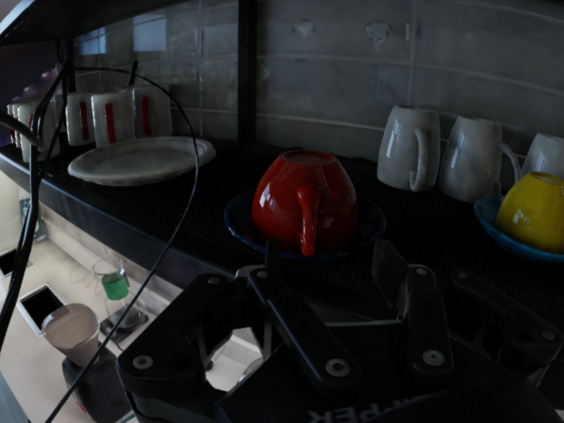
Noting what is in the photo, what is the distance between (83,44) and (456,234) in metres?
1.048

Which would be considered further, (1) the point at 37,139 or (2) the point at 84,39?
(2) the point at 84,39

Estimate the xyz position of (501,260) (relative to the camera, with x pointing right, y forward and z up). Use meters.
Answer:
(0.200, 0.239, -0.047)

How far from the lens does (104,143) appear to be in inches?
20.22

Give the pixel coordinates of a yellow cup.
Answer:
[544, 207]

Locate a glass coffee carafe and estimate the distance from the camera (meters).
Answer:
(109, 277), 0.830 meters

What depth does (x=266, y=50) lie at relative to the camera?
19.48 inches

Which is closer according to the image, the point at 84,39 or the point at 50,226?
the point at 84,39

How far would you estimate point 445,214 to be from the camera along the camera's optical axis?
0.326 meters

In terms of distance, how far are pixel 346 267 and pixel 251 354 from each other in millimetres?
694

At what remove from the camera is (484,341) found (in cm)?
10.0

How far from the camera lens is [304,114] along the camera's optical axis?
20.08 inches

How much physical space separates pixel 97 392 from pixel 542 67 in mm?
1028

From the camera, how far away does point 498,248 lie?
10.09 inches

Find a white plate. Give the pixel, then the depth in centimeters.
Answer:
(167, 158), 45.7 centimeters

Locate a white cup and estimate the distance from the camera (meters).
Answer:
(469, 167), 0.334 meters

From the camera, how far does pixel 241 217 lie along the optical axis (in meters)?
0.276

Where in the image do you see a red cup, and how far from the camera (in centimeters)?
(294, 192), 22.6 centimeters

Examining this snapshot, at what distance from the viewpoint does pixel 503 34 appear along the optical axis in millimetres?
313

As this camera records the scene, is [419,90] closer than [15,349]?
Yes

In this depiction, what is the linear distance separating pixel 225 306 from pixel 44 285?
1422 millimetres

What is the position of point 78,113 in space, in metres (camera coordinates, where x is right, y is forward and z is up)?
(-0.426, 0.540, 0.199)
